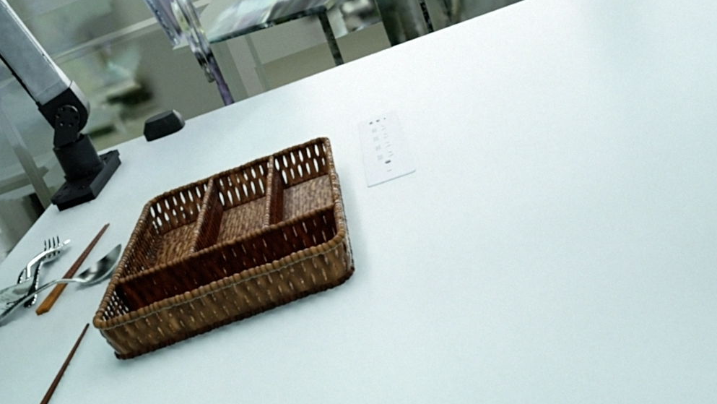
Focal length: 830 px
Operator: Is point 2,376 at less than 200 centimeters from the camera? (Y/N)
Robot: Y
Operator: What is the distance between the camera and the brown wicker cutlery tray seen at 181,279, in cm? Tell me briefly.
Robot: 82.7 centimeters.
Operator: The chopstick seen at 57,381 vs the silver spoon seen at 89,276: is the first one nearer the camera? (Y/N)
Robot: Y
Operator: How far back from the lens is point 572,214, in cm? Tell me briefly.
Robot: 72.6 centimeters, roughly.
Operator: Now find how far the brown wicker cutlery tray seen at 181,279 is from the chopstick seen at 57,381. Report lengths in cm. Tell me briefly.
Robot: Around 14.7 centimeters, point to point.
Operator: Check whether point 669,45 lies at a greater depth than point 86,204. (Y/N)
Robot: N
